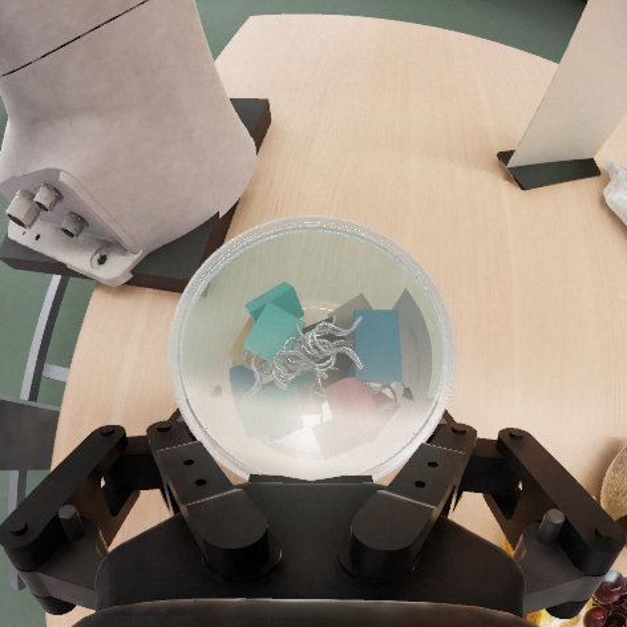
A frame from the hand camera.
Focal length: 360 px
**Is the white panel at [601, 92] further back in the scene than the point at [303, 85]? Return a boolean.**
False

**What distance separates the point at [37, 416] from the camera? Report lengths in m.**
Looks like 0.324 m.

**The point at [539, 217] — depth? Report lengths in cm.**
Maybe 24.4 cm.

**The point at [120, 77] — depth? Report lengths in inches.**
Approximately 4.5 in.

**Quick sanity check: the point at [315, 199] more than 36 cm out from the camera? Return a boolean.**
False

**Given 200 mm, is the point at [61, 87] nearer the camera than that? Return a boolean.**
True

